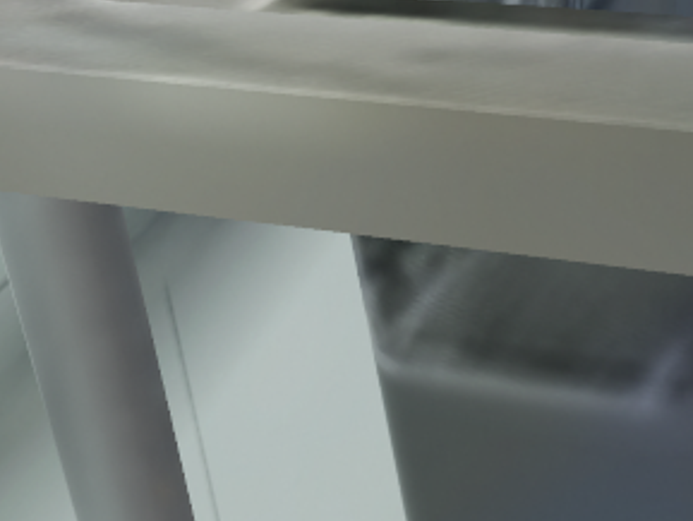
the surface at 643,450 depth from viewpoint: 523 mm
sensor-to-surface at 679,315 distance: 486 mm
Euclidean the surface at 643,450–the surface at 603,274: 69 mm
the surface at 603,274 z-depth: 490 mm
